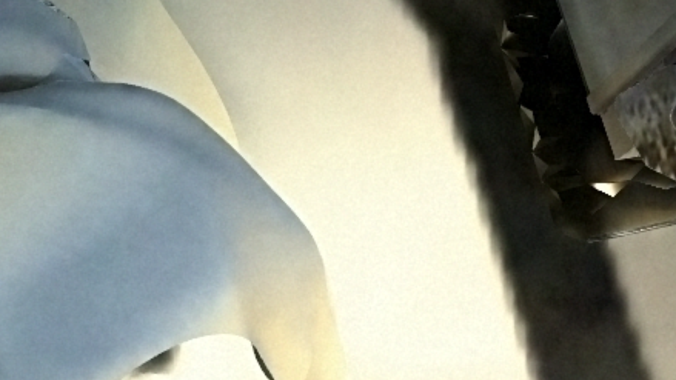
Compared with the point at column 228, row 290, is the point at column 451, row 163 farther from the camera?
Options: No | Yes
Yes
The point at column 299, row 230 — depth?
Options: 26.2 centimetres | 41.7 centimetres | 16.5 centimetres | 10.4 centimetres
16.5 centimetres
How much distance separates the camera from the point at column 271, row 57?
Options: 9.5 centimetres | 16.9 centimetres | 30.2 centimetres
30.2 centimetres
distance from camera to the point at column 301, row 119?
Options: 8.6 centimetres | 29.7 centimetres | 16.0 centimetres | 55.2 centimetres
29.7 centimetres
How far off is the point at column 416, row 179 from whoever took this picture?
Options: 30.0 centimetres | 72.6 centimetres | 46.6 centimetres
30.0 centimetres
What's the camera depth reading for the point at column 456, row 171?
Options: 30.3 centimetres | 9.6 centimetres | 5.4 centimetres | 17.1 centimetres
30.3 centimetres
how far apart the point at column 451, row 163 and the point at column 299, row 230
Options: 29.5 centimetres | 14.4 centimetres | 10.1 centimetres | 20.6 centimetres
14.4 centimetres
